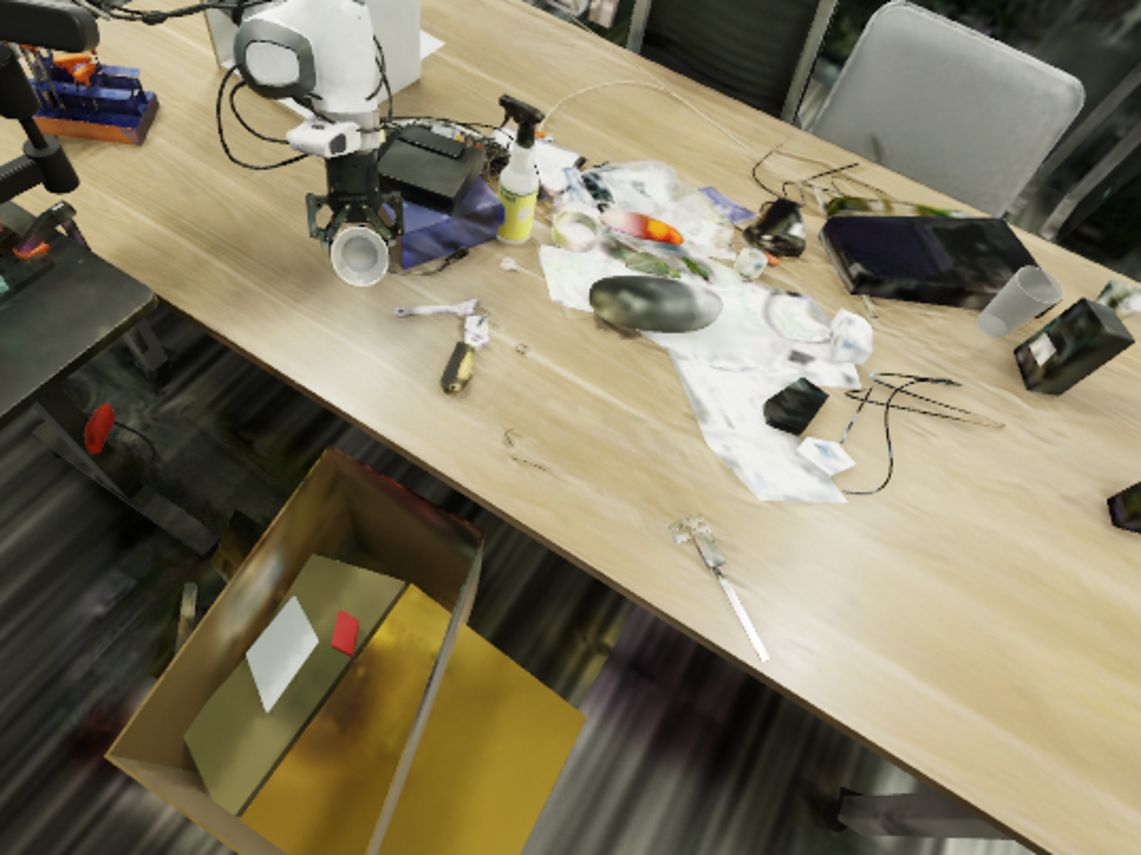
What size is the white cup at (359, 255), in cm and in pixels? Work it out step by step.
Actual size: about 9.0 cm
Edges: (359, 227), (359, 286)
Size in pixels = 286 - 227 = 59 px
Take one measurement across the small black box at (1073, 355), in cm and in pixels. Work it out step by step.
Actual size: about 11.4 cm
Edges: (1049, 321), (1088, 375)
Size in pixels = sqrt((1088 - 1049)^2 + (375 - 321)^2) = 67 px
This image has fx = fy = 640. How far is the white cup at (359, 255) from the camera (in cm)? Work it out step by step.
Depth = focal length * actual size / size in pixels = 640 * 9.0 / 59 = 97.6 cm
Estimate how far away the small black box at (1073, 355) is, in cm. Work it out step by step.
Depth = focal length * actual size / size in pixels = 640 * 11.4 / 67 = 108.9 cm
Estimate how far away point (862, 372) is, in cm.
116.8
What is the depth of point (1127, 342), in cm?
106.2
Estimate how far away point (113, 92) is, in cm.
118.1
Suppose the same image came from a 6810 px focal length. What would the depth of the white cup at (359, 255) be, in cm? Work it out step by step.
Depth = focal length * actual size / size in pixels = 6810 * 9.0 / 59 = 1038.8 cm
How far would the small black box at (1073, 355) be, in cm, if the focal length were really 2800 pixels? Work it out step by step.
Depth = focal length * actual size / size in pixels = 2800 * 11.4 / 67 = 476.4 cm
